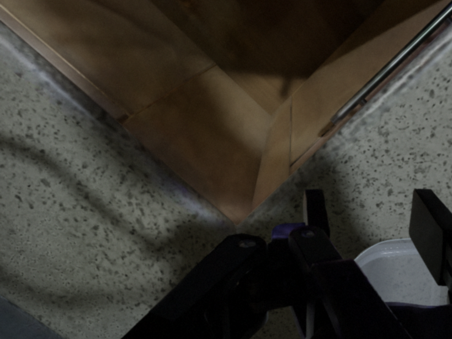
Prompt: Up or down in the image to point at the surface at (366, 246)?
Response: down

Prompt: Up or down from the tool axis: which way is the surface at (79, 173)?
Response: down

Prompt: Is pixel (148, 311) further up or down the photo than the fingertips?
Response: Down.

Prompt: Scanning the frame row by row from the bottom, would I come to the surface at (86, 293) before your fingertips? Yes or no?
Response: Yes.

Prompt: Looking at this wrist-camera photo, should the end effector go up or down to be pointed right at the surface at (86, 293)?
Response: down

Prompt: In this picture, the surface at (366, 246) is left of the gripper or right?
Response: right

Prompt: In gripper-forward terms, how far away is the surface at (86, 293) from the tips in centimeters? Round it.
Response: 26

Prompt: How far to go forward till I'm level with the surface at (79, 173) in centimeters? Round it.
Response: 26

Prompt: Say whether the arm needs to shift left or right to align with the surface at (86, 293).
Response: left

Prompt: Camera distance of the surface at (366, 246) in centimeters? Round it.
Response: 46

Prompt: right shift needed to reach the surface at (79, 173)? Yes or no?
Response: No.

